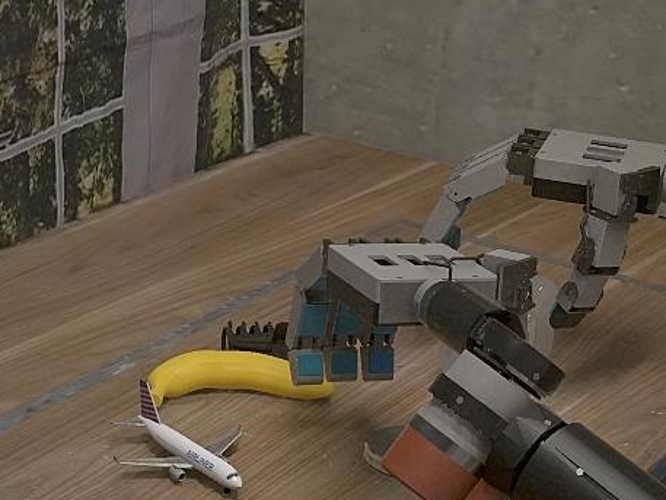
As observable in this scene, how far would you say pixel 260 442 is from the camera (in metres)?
1.973

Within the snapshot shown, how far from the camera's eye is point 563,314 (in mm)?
2088

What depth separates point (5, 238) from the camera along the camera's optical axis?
238.5cm

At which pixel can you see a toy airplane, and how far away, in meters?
[212, 458], 1.878 meters

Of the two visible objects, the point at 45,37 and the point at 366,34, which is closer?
the point at 45,37

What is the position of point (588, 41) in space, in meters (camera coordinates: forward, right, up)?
(2.656, 0.290, 0.237)

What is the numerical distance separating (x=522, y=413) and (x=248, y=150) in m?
1.243

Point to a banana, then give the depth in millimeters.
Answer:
(257, 373), 2060 millimeters

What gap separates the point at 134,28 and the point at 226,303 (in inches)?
15.13

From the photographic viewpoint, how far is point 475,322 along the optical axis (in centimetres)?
167.6

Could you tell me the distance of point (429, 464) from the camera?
5.286 ft

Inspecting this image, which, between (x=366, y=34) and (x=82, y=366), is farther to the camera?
(x=366, y=34)

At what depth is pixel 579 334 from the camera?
227.6 cm

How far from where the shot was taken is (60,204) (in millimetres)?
2459

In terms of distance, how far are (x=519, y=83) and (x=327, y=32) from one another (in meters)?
0.265

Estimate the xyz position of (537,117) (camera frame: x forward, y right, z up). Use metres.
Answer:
(2.712, 0.237, 0.154)

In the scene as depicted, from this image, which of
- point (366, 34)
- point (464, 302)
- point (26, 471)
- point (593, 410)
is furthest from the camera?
point (366, 34)

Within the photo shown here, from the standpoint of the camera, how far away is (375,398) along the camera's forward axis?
6.834ft

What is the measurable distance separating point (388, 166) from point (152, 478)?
93.2 centimetres
